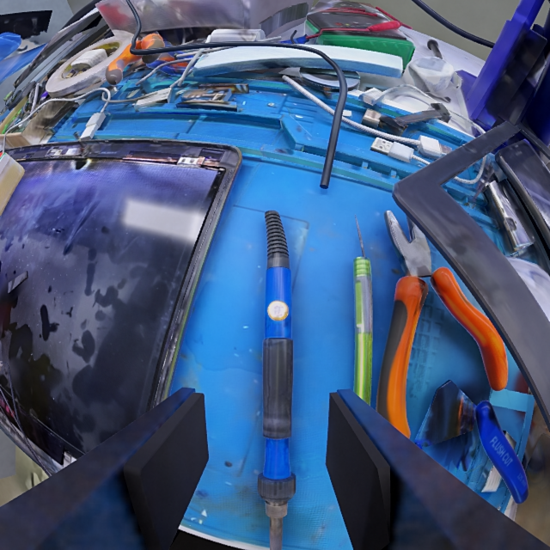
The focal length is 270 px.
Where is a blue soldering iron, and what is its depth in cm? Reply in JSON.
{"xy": [277, 361], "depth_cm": 11.1}
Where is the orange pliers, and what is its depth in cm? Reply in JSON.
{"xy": [113, 70], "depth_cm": 14.4}
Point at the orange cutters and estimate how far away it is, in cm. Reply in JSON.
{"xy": [390, 369], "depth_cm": 10.9}
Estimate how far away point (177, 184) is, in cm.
14.8
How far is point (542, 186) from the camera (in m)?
0.125
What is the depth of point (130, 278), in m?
0.130
